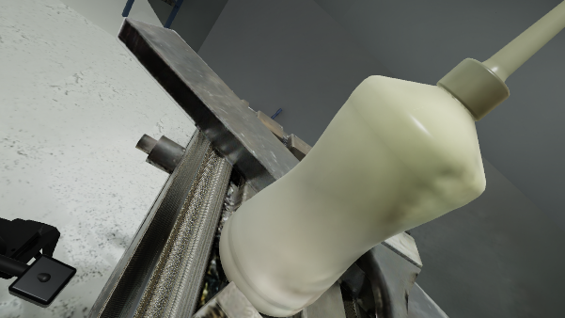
The point at (296,309) vs the white squeeze bottle at (390,148): how much deeper into the scene is the first, in centimetres? Answer: 5cm behind.
What distance is the point at (252,307) from the camera at, in centimetres? Answer: Somewhere near 13cm.
How far back from the lens is the flat steel bar at (203,98), in centimetres? Answer: 25cm.
